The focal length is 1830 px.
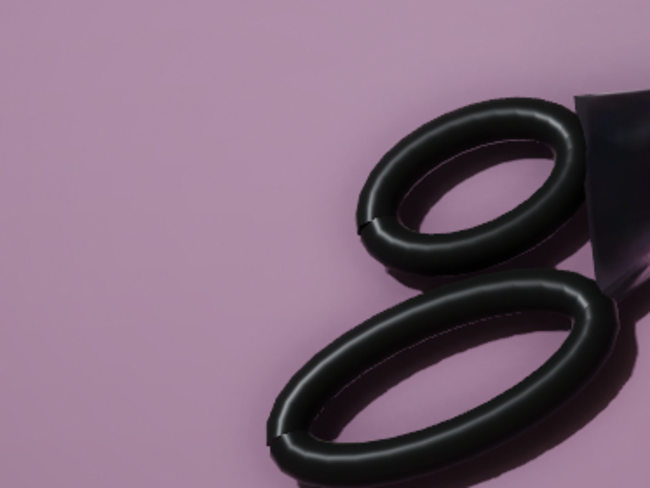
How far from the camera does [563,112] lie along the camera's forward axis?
300 mm

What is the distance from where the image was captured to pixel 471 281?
0.292 metres

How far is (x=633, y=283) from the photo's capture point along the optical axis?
28.7cm

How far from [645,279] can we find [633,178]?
0.016 m

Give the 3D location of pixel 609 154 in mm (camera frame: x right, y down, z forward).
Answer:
(46, -15, 294)

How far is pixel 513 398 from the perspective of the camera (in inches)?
11.07

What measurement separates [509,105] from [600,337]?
44 mm

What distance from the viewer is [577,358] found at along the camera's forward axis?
0.922 feet

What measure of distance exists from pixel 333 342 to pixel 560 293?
3.7cm

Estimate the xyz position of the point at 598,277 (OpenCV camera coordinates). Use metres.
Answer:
(0.043, 0.005, 0.286)

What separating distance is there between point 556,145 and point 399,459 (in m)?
0.058

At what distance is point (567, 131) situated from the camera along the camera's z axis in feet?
0.975

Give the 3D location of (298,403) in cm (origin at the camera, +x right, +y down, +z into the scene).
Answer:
(-0.4, 2.5, 29.1)

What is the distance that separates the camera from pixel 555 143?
29.9cm

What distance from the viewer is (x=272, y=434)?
0.290 meters

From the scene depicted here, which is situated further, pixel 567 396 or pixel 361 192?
pixel 361 192

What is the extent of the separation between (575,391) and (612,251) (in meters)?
0.023

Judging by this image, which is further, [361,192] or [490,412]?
[361,192]

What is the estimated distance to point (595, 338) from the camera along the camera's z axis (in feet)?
0.924

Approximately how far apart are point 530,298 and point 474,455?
1.04 inches
